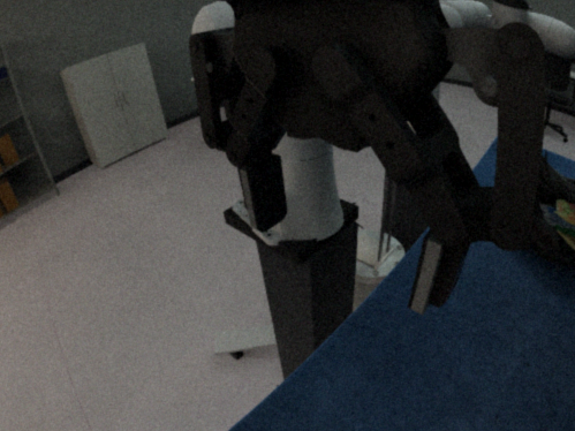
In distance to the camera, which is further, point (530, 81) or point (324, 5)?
point (324, 5)

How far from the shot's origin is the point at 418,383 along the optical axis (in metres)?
0.324

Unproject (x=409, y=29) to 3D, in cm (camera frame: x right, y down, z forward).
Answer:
(3.2, -4.8, 6.9)

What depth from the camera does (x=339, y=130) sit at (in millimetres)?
102

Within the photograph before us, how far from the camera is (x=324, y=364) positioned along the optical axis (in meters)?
0.364

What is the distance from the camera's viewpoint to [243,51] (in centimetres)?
11.2

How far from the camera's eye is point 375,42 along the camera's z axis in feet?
0.255

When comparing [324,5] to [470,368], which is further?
[470,368]

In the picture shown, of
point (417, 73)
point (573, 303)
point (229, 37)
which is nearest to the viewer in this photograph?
point (417, 73)

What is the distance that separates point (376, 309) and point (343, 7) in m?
0.412

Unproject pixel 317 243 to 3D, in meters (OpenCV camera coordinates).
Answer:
(0.050, 0.047, 0.538)

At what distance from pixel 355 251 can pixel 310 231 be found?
15.4 cm

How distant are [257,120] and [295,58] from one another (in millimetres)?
30

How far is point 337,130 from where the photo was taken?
10.3 centimetres

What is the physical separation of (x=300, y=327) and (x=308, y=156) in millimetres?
383

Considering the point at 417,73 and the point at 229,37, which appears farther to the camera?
the point at 229,37

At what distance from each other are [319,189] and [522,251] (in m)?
0.394

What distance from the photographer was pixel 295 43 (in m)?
0.095

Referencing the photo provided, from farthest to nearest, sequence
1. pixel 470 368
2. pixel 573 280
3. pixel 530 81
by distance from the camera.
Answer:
pixel 573 280, pixel 470 368, pixel 530 81

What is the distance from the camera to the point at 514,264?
18.04 inches

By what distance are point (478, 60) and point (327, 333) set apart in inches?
27.27

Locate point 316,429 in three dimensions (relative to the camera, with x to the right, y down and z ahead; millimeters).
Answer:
(36, 229, 294)

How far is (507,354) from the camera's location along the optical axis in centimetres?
32.9
